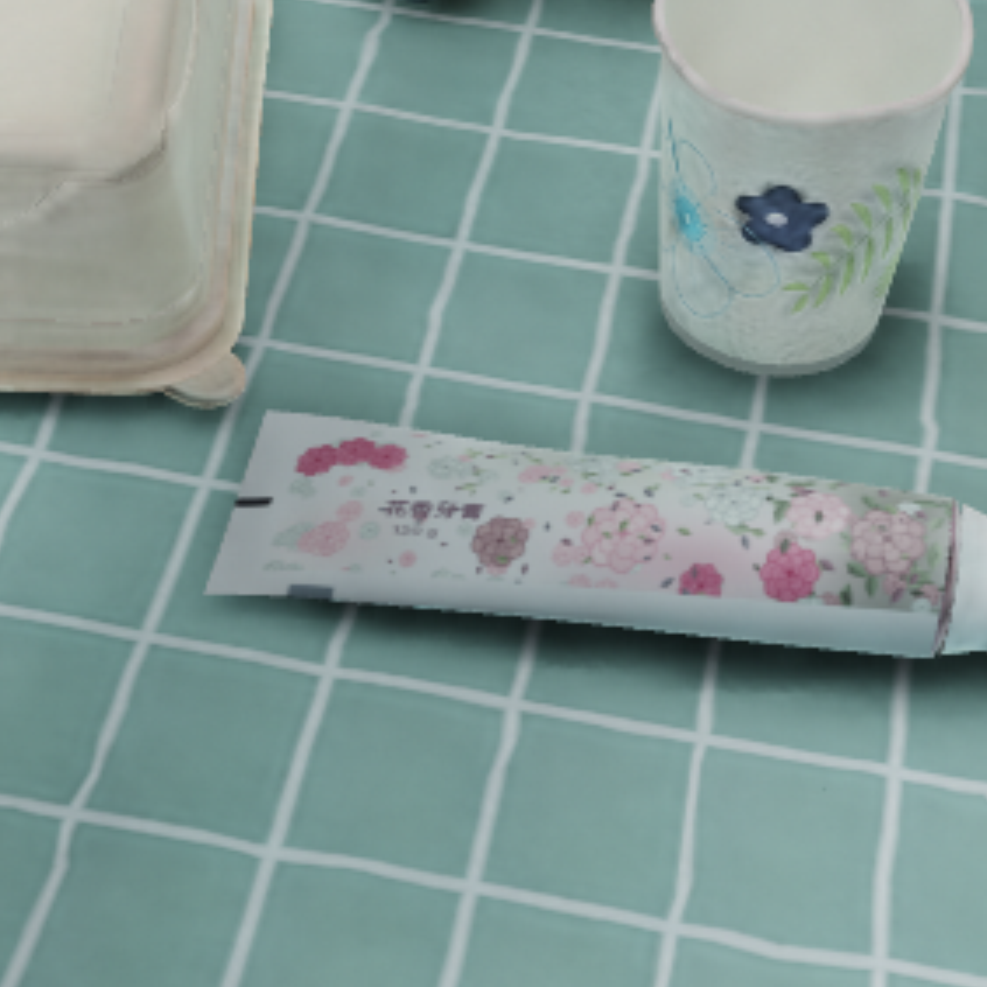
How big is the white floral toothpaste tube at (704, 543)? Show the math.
Actual span: about 15.6 cm
Opposite edges: (234, 501), (958, 566)
Span in the image = sqrt((958 - 234)^2 + (566 - 501)^2) = 727 px
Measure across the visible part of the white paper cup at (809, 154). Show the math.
Actual span: about 6.1 cm
Opposite edges: (661, 154), (933, 154)
Span in the image = 933 - 661 = 272 px
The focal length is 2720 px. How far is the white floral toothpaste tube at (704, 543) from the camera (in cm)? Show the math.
Depth = focal length * actual span / span in the image = 2720 * 15.6 / 727 = 58.4 cm
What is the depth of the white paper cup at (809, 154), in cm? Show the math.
Depth = focal length * actual span / span in the image = 2720 * 6.1 / 272 = 61.0 cm
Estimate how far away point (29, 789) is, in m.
0.538
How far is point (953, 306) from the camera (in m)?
0.664
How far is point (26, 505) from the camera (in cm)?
59.8
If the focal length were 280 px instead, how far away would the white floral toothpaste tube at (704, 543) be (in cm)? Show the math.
Depth = focal length * actual span / span in the image = 280 * 15.6 / 727 = 6.0 cm
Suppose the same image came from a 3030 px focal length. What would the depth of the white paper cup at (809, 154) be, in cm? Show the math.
Depth = focal length * actual span / span in the image = 3030 * 6.1 / 272 = 68.0 cm
